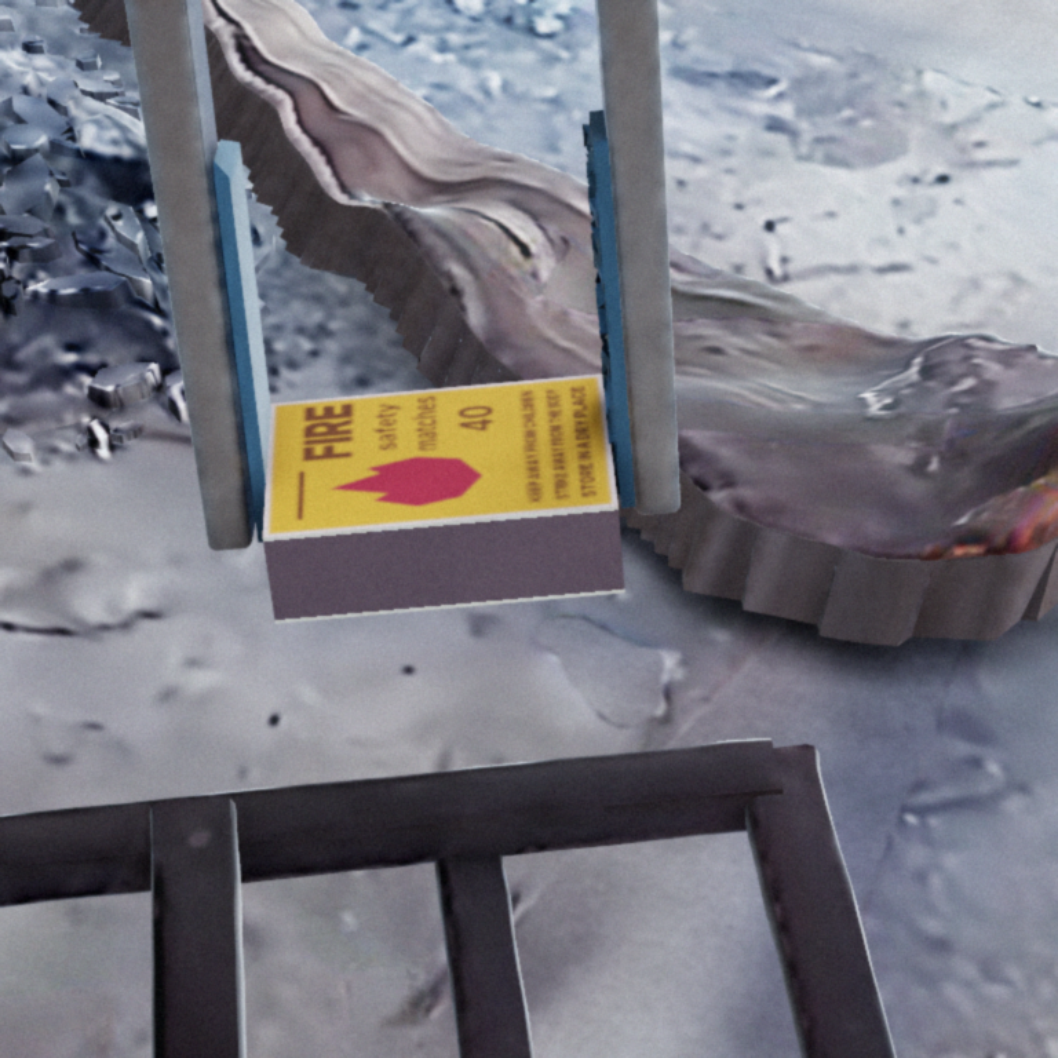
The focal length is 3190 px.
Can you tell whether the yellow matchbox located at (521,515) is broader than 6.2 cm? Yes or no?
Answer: No.
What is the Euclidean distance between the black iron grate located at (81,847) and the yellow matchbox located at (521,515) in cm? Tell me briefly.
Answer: About 8.7 cm.
